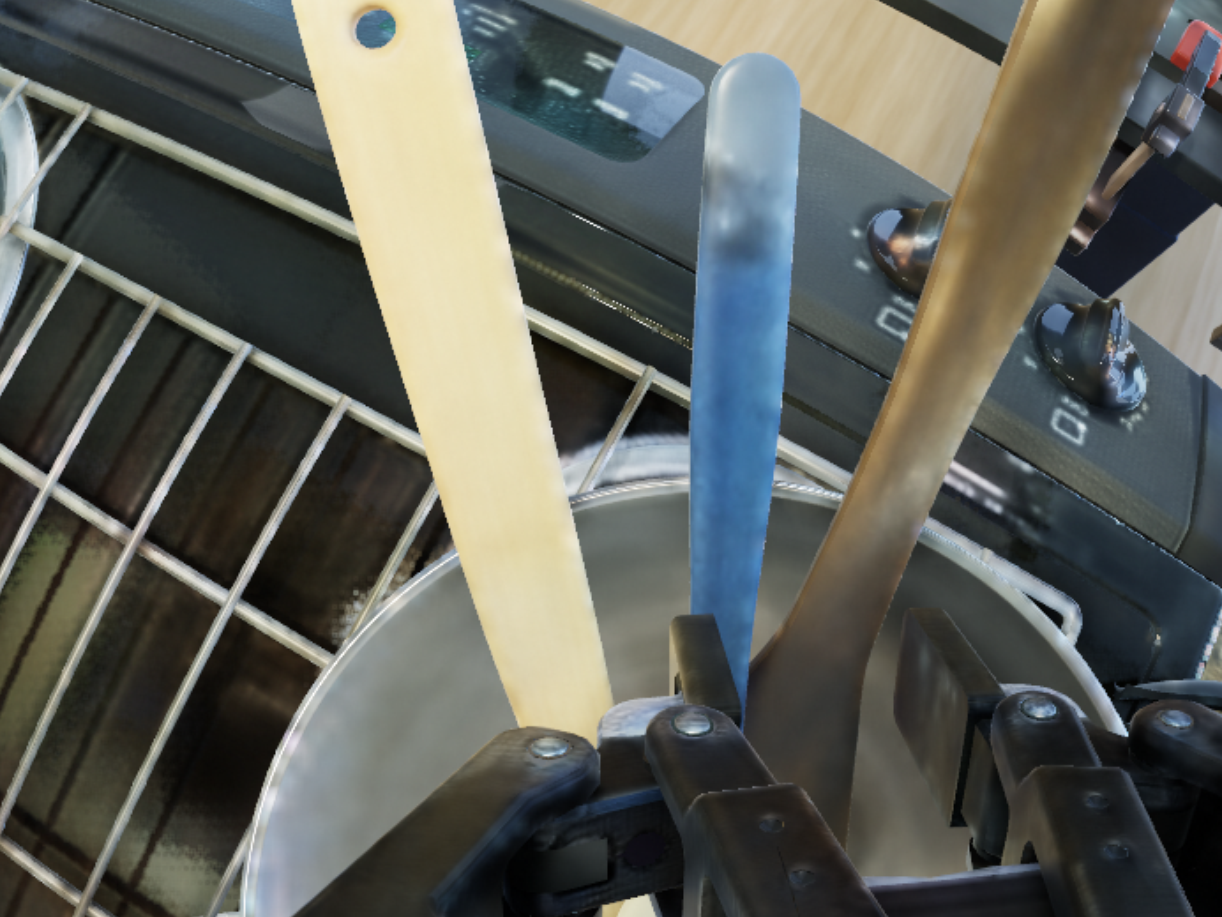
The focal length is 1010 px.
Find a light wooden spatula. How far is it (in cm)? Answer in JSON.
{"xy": [525, 529], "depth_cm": 19.6}
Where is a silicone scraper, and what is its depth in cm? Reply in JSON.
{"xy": [728, 488], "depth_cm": 19.3}
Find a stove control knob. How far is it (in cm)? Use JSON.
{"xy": [1095, 352], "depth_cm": 35.3}
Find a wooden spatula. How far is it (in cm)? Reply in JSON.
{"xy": [1069, 43], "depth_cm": 13.5}
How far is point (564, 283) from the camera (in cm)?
35.6
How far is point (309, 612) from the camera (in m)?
0.338
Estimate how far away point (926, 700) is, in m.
0.153
